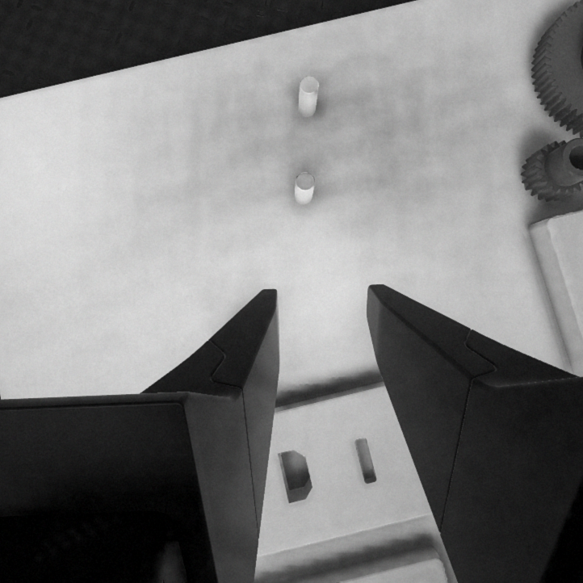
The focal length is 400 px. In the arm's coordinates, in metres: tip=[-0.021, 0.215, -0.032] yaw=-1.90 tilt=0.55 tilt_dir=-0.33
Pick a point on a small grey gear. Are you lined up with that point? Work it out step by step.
Small grey gear: at (567, 175)
Going straight down, the gripper lands at: (310, 308)
Gap right in the image ≈ 0.100 m
Gap up in the image ≈ 0.046 m
Image right, in the arm's axes = (cos(yaw), sin(yaw)) = (cos(-1.90), sin(-1.90)) = (-0.323, -0.946)
Image up, in the arm's axes = (-sin(yaw), cos(yaw)) = (0.946, -0.323)
Move = gap right * image right + gap up * image up = 0.100 * (-0.323, -0.946) + 0.046 * (0.946, -0.323) = (0.011, -0.109) m
Goal = tip + move = (-0.021, 0.215) + (0.011, -0.109) = (-0.010, 0.106) m
Length of the move = sqrt(0.011^2 + (-0.109)^2) = 0.110 m
Lined up (within 0.02 m)? 0.110 >= 0.02, so no
